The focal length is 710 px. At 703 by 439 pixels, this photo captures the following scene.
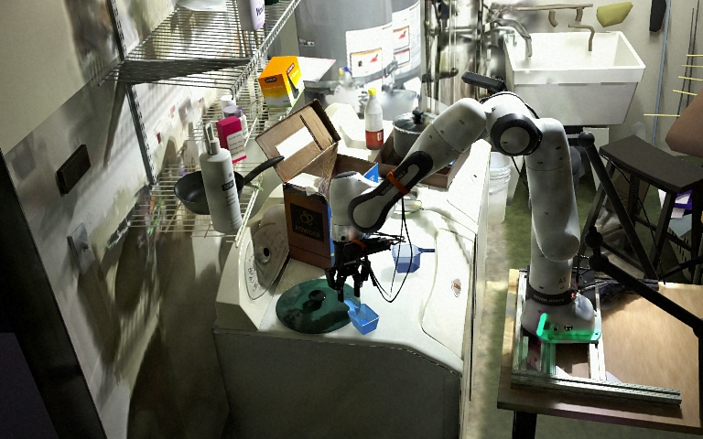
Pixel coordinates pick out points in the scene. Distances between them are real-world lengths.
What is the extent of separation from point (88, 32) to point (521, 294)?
141.6 cm

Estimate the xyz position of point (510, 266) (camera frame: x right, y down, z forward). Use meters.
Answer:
(0.830, 0.246, 3.693)

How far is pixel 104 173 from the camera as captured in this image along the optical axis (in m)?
1.79

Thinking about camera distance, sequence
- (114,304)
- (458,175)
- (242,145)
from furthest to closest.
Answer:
(458,175) > (242,145) > (114,304)

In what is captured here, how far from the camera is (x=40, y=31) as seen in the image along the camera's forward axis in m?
1.51

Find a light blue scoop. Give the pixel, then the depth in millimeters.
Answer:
(371, 318), 1946 millimeters

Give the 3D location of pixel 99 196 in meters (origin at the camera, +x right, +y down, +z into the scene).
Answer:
(-0.631, -0.058, 1.769)

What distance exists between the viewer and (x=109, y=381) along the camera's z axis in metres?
1.83

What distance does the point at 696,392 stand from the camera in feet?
6.01

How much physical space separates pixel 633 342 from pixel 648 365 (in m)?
0.09

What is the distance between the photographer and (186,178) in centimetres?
199.6

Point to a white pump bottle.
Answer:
[210, 164]

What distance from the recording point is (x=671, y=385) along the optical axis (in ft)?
6.10

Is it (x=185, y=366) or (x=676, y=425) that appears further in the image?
(x=185, y=366)

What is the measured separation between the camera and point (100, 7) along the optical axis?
1.76m

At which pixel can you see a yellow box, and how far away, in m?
(283, 70), 2.401 m

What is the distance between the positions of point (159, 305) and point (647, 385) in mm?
1404

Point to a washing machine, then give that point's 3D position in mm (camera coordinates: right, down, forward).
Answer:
(439,313), at (254, 269, 2031)

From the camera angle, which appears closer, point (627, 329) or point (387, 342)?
point (387, 342)

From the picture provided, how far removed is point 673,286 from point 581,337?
45.3 centimetres

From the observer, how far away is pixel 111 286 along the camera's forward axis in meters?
1.84
